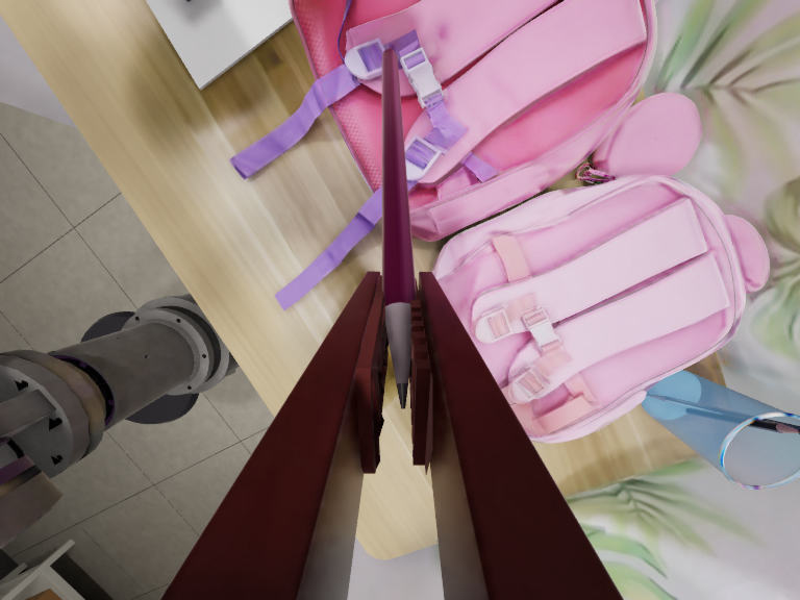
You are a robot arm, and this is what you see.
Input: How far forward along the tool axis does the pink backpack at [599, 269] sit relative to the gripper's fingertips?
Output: That'd be 19.9 centimeters.
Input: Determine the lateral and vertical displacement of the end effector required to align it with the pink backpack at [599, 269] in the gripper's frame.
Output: Go 21.6 centimeters right and 4.6 centimeters down.
